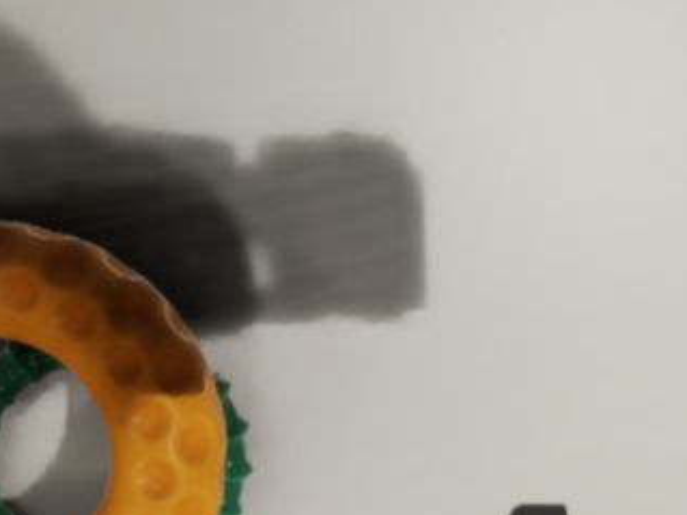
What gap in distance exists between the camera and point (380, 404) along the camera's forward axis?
0.971ft

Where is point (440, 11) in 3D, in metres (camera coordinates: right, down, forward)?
(0.020, -0.050, 0.279)

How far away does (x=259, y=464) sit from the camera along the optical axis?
296 millimetres

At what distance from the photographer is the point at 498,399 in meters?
0.299

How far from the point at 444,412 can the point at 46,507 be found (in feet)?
0.292

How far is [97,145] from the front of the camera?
0.278 meters

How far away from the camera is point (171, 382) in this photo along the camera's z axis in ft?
0.836

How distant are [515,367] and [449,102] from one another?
0.061 metres

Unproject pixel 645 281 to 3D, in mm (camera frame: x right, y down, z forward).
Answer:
(67, 5, 296)

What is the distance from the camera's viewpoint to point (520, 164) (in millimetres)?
287

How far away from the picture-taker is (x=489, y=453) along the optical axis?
301 mm

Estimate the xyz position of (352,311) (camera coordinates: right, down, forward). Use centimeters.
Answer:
(0.2, 1.2, 29.1)

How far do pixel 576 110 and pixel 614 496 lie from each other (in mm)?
90

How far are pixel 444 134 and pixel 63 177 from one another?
79 millimetres

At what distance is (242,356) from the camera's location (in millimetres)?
290

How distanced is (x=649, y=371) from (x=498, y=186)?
0.185ft

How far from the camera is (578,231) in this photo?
29.2 centimetres

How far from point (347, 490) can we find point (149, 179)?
3.20 inches
